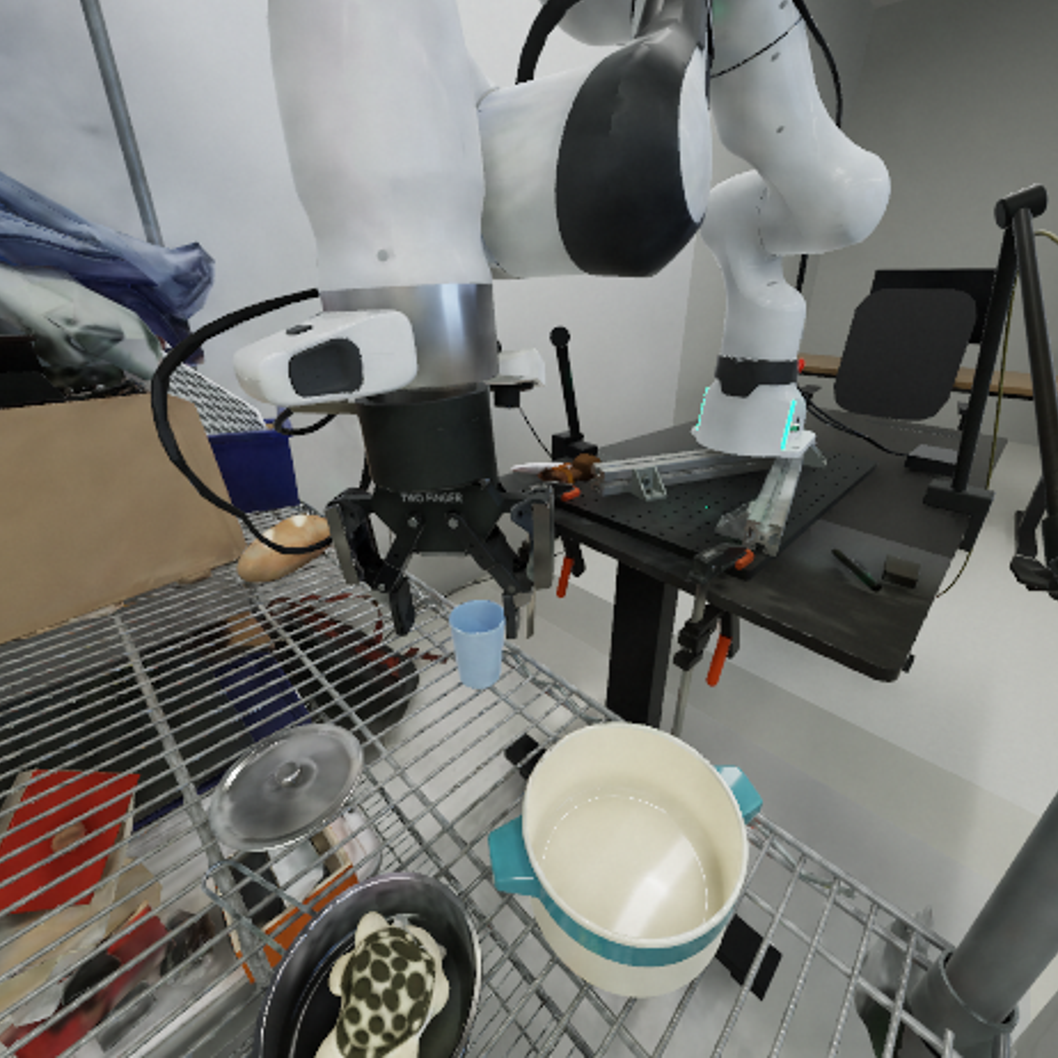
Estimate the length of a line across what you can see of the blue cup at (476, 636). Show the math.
Physical span ≈ 7.8 cm
Edges: (476, 599), (476, 689)
Span in pixels = 689 - 599 = 90 px
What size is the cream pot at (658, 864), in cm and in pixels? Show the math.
Physical span ≈ 11.5 cm
Edges: (522, 806), (732, 908)
Span in pixels = √((732 - 522)² + (908 - 806)²) = 233 px
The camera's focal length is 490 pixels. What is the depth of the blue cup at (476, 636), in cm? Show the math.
Distance = focal length · physical span / span in pixels = 490 · 7.8 / 90 = 42.5 cm
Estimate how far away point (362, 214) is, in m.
0.208
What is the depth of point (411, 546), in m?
0.301
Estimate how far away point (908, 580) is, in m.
0.546
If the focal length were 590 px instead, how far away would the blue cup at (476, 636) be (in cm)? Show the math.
Distance = focal length · physical span / span in pixels = 590 · 7.8 / 90 = 51.1 cm
